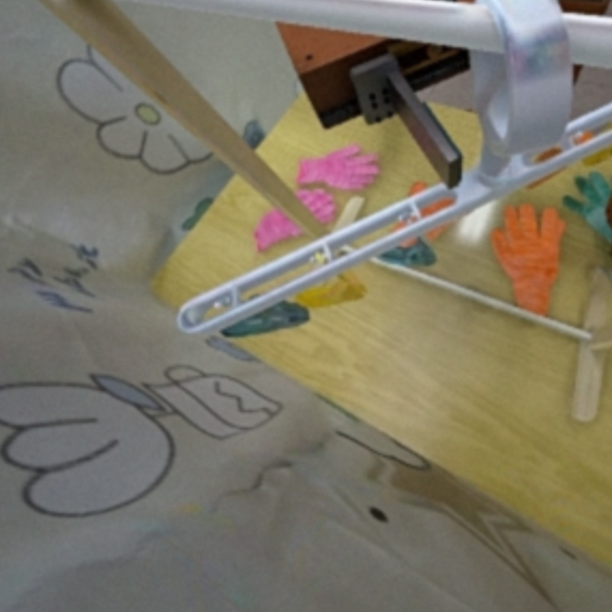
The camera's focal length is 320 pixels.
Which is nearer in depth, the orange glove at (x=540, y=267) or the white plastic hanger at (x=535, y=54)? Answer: the white plastic hanger
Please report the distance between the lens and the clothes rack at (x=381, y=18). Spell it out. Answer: nine centimetres
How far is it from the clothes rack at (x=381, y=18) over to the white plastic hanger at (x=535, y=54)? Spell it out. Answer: six centimetres
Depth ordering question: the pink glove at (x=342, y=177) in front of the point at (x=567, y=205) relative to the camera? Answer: nope
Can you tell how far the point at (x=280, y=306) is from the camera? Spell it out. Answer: twenty-three centimetres
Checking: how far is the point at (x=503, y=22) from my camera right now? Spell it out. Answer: six centimetres
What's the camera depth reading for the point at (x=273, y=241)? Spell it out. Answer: sixty-two centimetres
